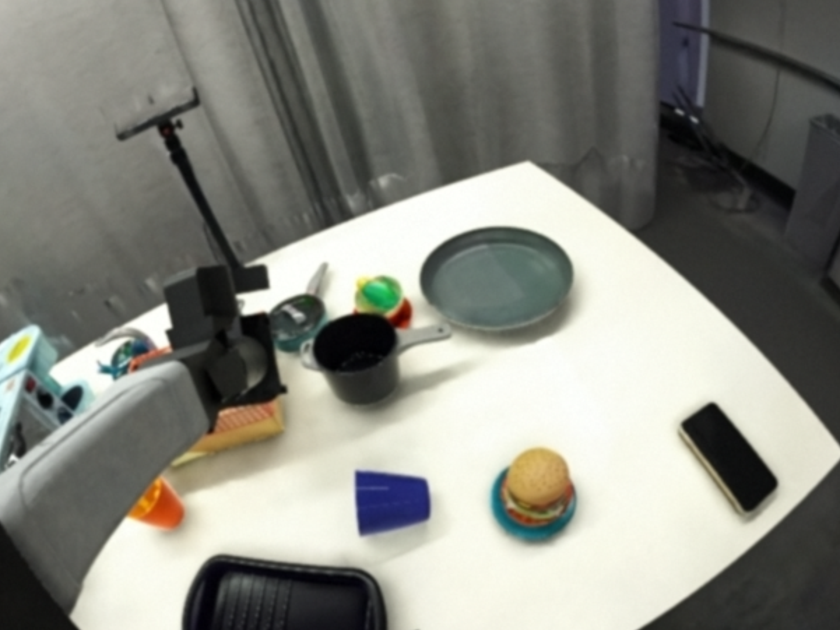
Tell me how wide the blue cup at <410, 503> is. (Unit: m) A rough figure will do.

Close to 0.08 meters.

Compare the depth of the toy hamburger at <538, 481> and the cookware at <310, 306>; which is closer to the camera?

The toy hamburger is nearer.

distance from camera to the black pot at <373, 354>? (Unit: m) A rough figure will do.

It's 0.67 meters away.

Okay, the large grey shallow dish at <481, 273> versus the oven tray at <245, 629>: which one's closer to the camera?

the oven tray

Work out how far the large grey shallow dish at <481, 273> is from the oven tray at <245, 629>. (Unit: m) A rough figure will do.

roughly 0.64 meters

